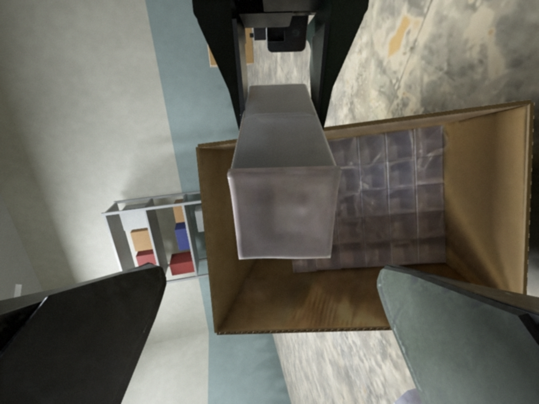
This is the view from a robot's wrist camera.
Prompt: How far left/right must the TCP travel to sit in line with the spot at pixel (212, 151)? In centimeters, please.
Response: Estimate: 8.2 cm to the left.

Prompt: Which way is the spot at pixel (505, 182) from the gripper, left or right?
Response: The answer is right.

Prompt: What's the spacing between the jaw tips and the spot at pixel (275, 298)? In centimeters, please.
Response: Close to 38.9 cm.

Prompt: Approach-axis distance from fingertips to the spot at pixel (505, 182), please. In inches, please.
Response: Still 8.2 in.

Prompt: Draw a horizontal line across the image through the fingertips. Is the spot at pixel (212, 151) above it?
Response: Yes.

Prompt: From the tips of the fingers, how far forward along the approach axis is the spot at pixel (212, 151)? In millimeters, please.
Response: The spot at pixel (212, 151): 283 mm.

